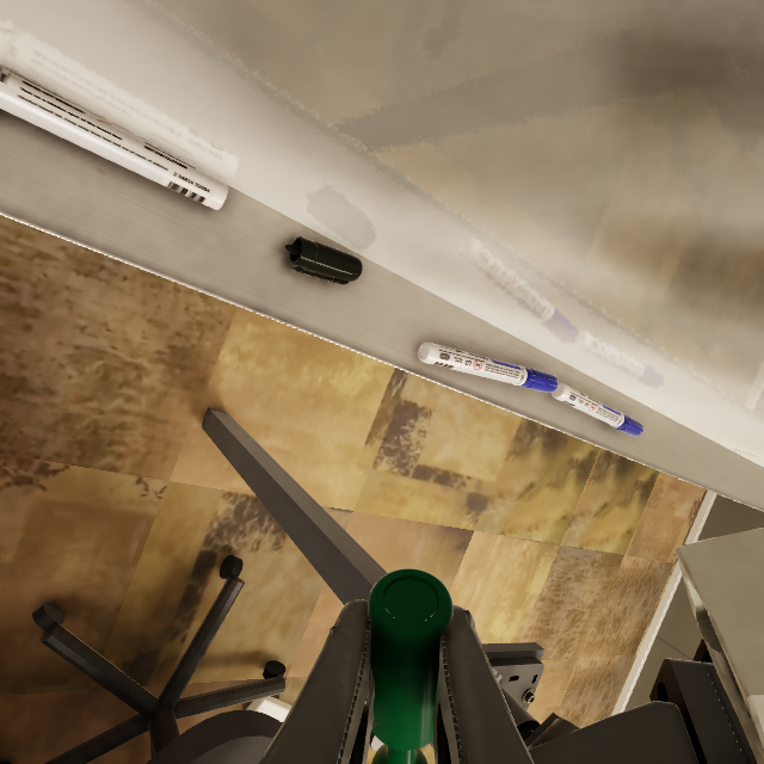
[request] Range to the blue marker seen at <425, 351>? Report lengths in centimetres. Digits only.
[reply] 35.5
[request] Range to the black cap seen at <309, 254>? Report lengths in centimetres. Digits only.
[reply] 28.6
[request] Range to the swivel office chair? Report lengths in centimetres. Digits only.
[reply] 81.0
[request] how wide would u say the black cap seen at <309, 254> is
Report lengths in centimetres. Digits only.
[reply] 1.9
